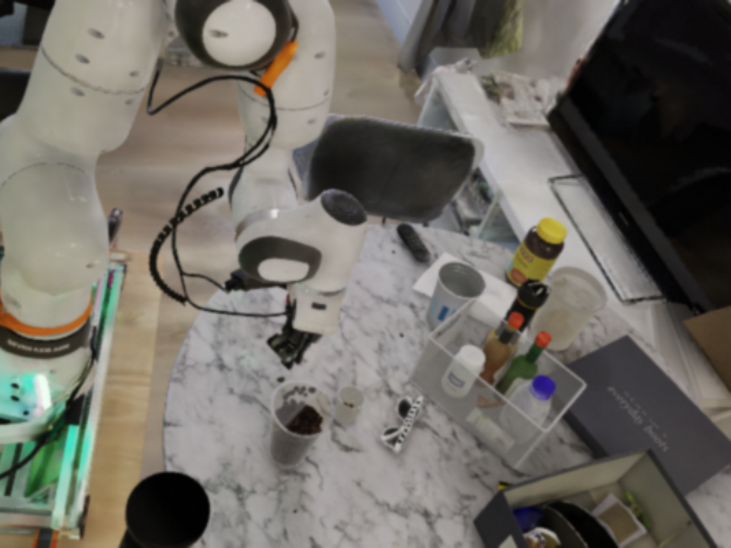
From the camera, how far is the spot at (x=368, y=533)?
The depth is 1.20 m.

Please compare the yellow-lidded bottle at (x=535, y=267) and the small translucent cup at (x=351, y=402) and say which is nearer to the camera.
The small translucent cup is nearer the lens.

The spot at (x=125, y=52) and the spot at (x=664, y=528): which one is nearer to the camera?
The spot at (x=125, y=52).

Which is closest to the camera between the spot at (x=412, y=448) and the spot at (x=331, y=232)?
That would be the spot at (x=331, y=232).

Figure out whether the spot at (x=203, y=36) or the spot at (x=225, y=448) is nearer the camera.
The spot at (x=203, y=36), it seems.

